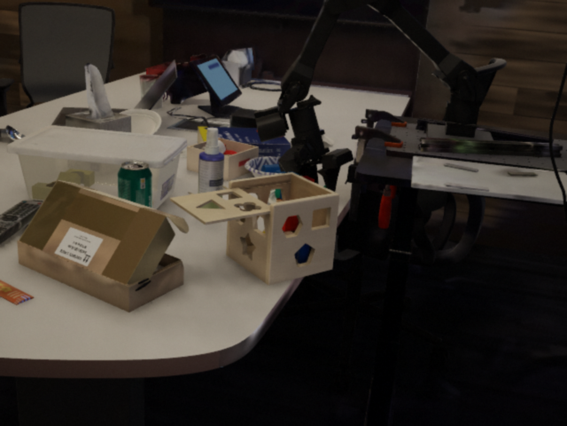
Prompt: From the camera's point of view, is the brown cardboard box @ (57, 245) more than 5 feet away? Answer yes or no.
Response: no

Prompt: I'm trying to figure out if the black tablet display @ (214, 70) or the white rectangular panel @ (472, 172) is closer to the camera. Which?
Response: white rectangular panel

Prompt: hey which is further back, the orange packet @ (14, 292) or pixel (394, 85)
Response: pixel (394, 85)

Prompt: How far is pixel (458, 421) located from the brown cardboard box @ (57, 245) (feet)? Number only.
Response: 4.7

Prompt: Pixel (426, 394) vs pixel (57, 211): is the first one farther from the camera? Answer yes or no.
Response: yes

Prompt: depth of pixel (458, 421) relative to the wooden box @ (308, 200), how much more
Answer in feet. Number only.
Response: 3.0

Prompt: From this vantage point, how far off is pixel (383, 332) (feet)? Number only.
Response: 5.4

